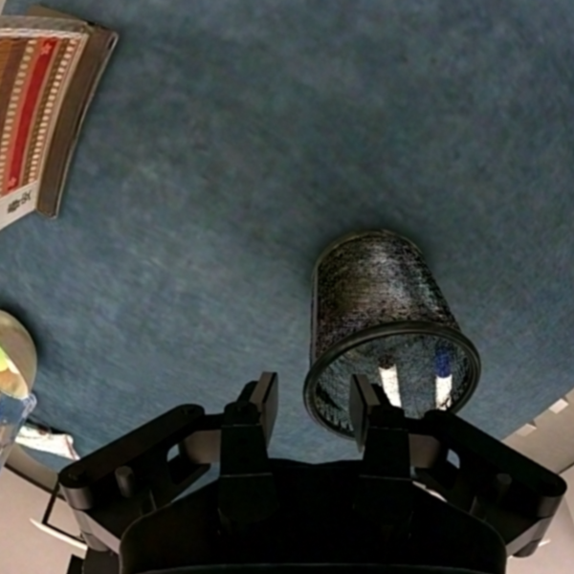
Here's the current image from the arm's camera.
Operator: Of the two, the black pen cup at pixel 370,298 and the cream bowl at pixel 11,344, which is closest to the camera?
Robot: The black pen cup.
Operator: Which is farther out, the white snack bag at pixel 38,440 or pixel 330,53?
Robot: The white snack bag at pixel 38,440.
Operator: between the printed rectangular panel at pixel 20,73 and the metal stand at pixel 57,166 which is further from camera
Robot: The metal stand.
Operator: How far from the camera would you say pixel 485,71 is?
Robot: Roughly 0.138 meters.
Operator: Looking at this photo, what's the depth of pixel 514,356?
Robot: Roughly 0.259 meters.
